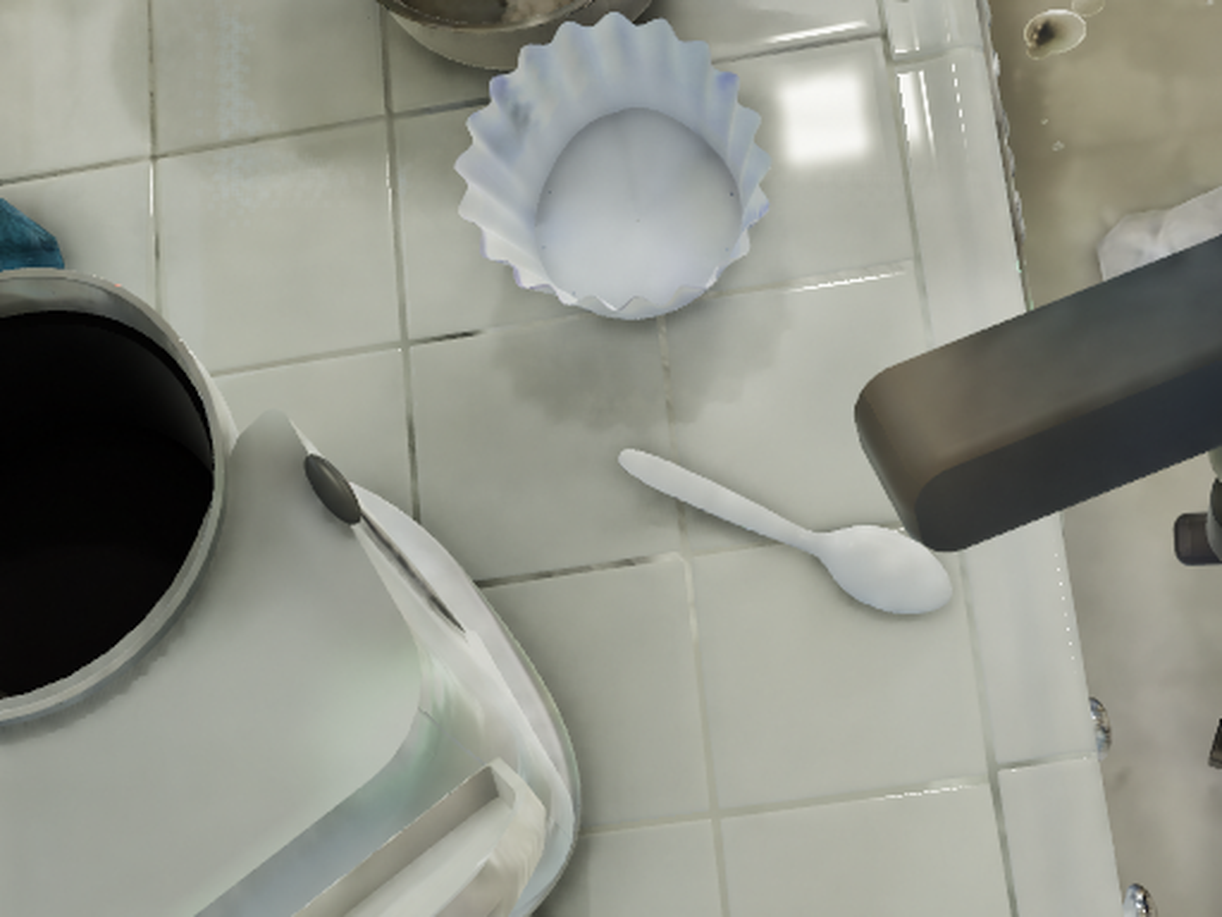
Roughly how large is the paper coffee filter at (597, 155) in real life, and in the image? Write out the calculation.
Real size: about 12.4 cm
Endpoints: (492, 97), (749, 240)
Size in the image = sqrt((749 - 492)^2 + (240 - 97)^2) = 294 px
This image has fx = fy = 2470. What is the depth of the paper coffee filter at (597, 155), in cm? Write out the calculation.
Depth = focal length * real size / size in the image = 2470 * 12.4 / 294 = 104.2 cm
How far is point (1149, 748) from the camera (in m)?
1.868
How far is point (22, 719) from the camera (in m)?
0.720
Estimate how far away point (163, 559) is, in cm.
81.0
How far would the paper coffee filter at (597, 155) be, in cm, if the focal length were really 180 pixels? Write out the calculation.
Depth = focal length * real size / size in the image = 180 * 12.4 / 294 = 7.6 cm
